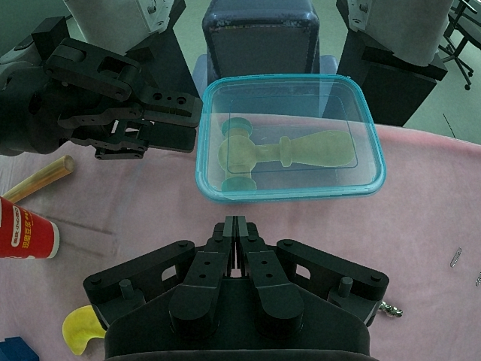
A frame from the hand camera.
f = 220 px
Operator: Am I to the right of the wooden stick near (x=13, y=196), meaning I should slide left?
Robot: Yes
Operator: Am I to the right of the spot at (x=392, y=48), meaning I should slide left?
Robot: No
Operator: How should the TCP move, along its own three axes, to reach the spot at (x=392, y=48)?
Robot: 9.1 inches to the right; 8.4 inches up; 4.4 inches forward
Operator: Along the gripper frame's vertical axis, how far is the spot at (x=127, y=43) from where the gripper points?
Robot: 9.3 inches up
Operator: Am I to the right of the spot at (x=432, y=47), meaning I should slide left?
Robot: No
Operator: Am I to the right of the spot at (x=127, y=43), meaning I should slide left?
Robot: Yes
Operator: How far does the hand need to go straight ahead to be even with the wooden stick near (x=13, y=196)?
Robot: 3.3 inches
